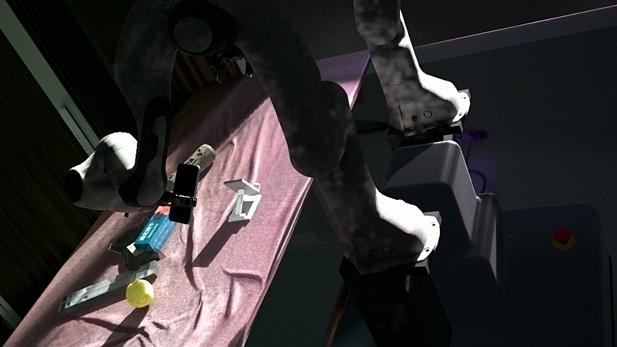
Work out whether the white drink bottle near <201, 159> or the yellow ball near <143, 295> is the more distant one.

The white drink bottle

Which has the larger distance to the camera, the smartphone near <190, 182> or the surface at <220, 158>?

The surface at <220, 158>

I need the actual distance from the surface at <197, 128> to the long grey bar near <97, 294>, not the on-screen one.

0.79 metres

Between the surface at <197, 128> and the plastic bag near <129, 258>, which is nearer the lens?

The plastic bag near <129, 258>

Find how much deeper the white phone stand near <247, 205> is than the surface at <365, 308> in this image.

0.29 metres

Estimate how far from the lens the long grey bar near <97, 294> is.

1.86 metres

Let me know the depth of the surface at <112, 172>.

1.44 metres

